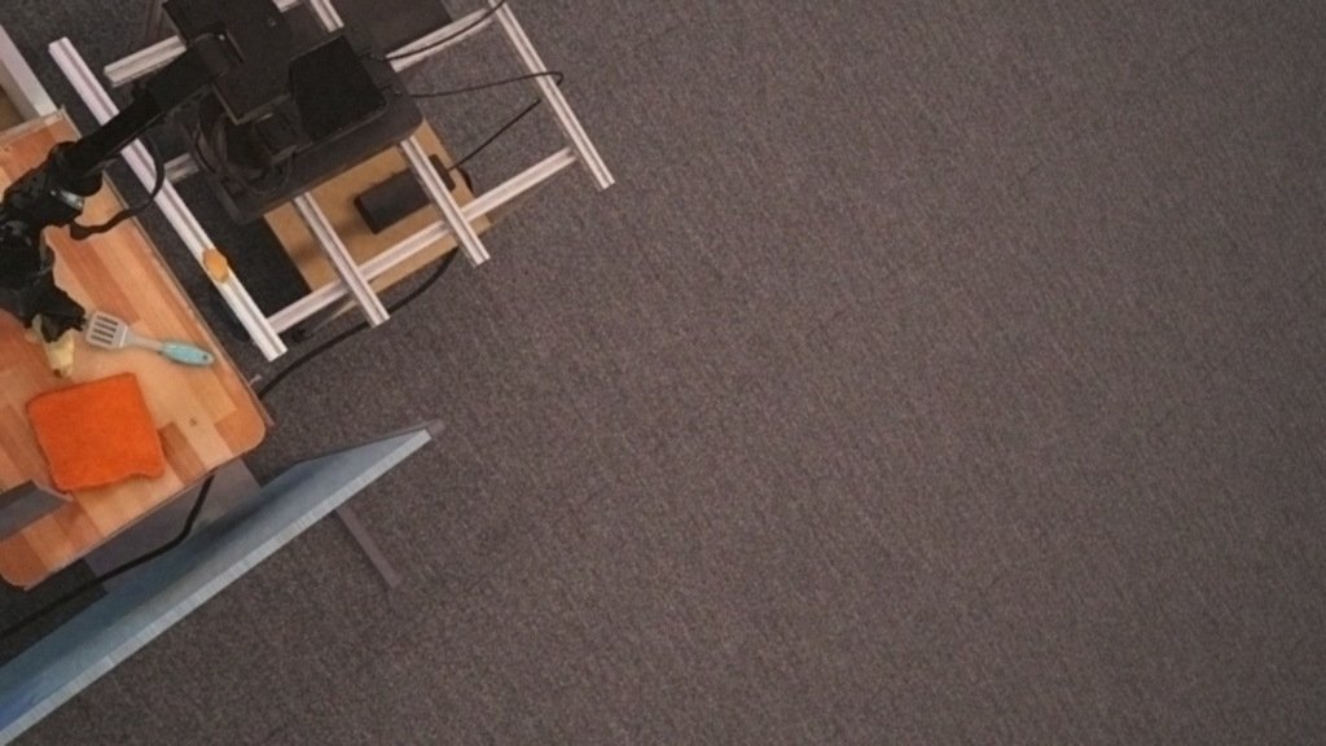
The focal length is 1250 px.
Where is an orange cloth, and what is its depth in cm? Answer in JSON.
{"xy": [106, 409], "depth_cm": 125.8}
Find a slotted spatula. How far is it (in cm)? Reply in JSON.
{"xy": [174, 351], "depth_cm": 129.2}
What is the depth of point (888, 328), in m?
2.36
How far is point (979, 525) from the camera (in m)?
2.39
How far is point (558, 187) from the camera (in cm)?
209.7
